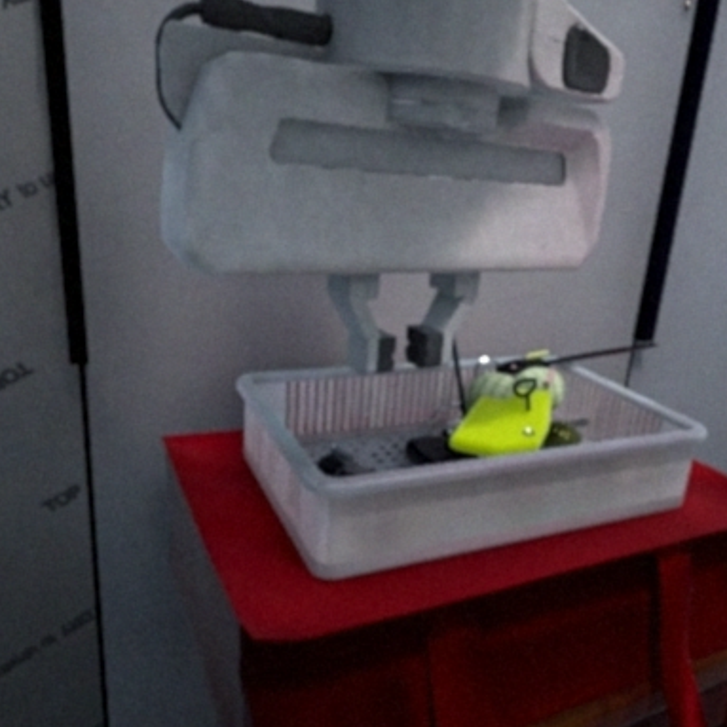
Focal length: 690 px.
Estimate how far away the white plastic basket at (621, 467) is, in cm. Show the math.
Actual size ~ 23.9 cm
Edges: (256, 477), (692, 452)
Size in the image = sqrt((692 - 256)**2 + (477 - 452)**2) = 437 px
Depth = focal length * actual size / size in the image = 690 * 23.9 / 437 = 37.7 cm
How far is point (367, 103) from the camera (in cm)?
25.0
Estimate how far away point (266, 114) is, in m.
0.23
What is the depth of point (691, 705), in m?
0.38
